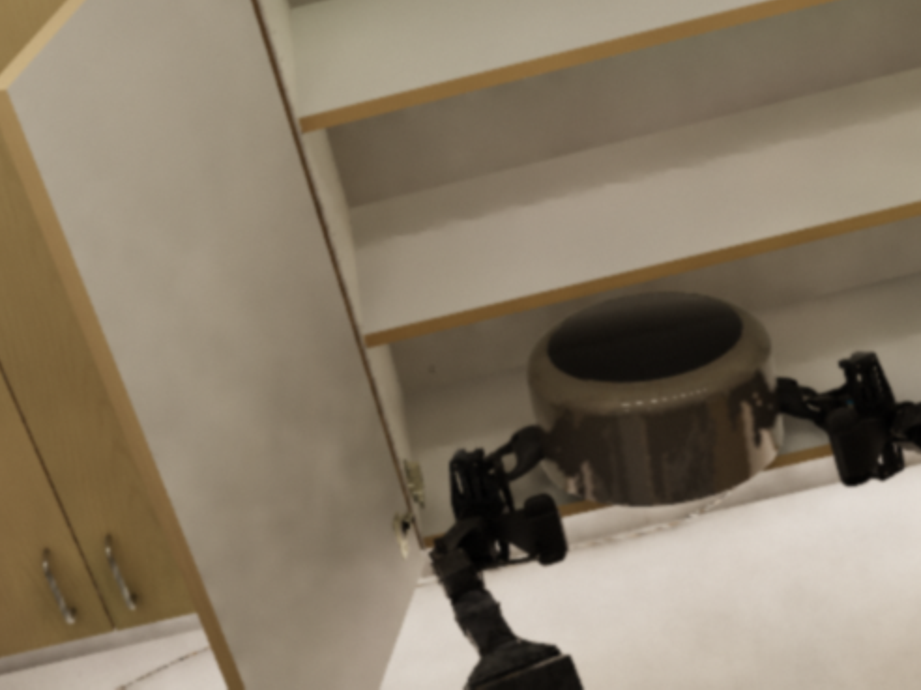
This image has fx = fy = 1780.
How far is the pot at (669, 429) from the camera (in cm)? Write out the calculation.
Real size ≈ 33.4 cm
Edge pixels: (529, 399), (802, 399)
Size in the image = 802 - 529 = 273 px
Depth = focal length * real size / size in the image = 1780 * 33.4 / 273 = 217.8 cm
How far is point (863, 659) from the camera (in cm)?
230.6
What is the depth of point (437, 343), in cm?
240.9
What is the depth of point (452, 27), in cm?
199.2
